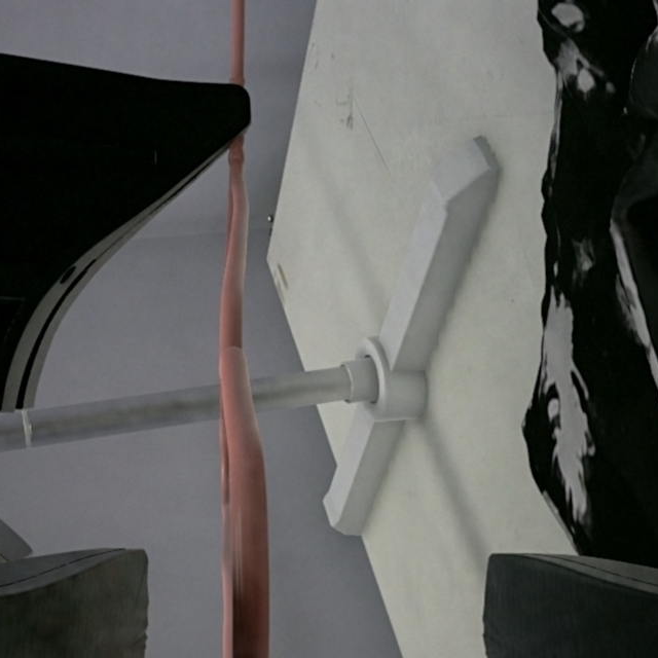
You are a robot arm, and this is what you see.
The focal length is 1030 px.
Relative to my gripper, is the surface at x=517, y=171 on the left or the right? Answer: right
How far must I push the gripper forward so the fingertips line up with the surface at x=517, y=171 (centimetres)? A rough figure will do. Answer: 39 centimeters
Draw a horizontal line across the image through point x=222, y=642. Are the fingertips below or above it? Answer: above
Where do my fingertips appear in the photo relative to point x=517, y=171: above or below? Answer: below
